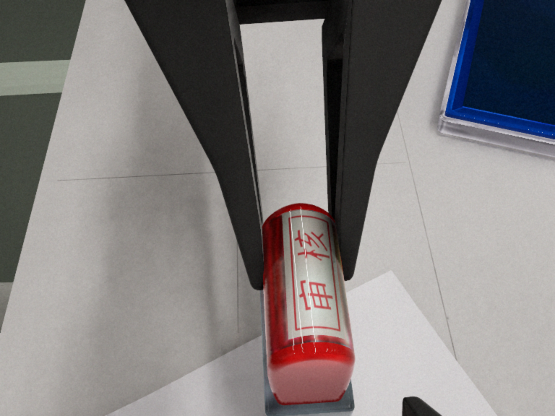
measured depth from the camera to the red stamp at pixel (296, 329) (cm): 11.0
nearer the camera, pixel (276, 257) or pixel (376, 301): pixel (276, 257)
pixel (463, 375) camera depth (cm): 21.3
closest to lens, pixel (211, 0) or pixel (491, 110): pixel (211, 0)
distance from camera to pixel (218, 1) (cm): 9.8
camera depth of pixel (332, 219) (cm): 13.1
